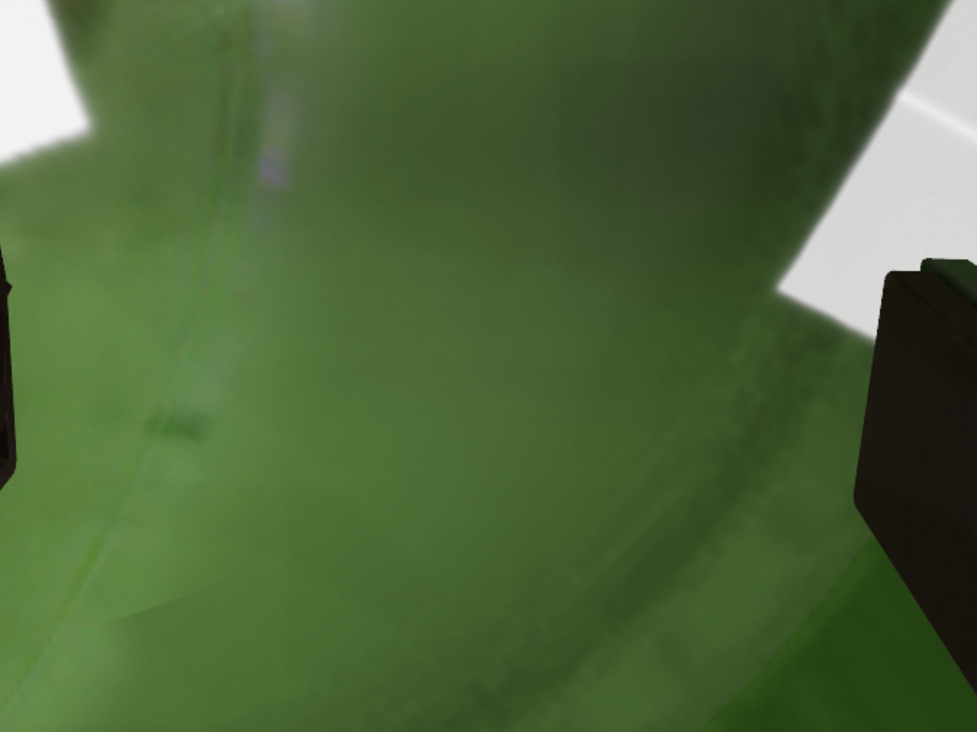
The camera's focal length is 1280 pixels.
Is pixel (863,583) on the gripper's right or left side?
Right, that's it.
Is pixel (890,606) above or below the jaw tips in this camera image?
In the camera image, pixel (890,606) is below the jaw tips.
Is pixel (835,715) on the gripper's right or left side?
Right, that's it.
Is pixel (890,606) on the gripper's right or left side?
Right, that's it.
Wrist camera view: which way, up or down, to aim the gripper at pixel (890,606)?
Needs to go down.
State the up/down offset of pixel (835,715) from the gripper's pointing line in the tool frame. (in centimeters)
Offset is 7.1 cm down.
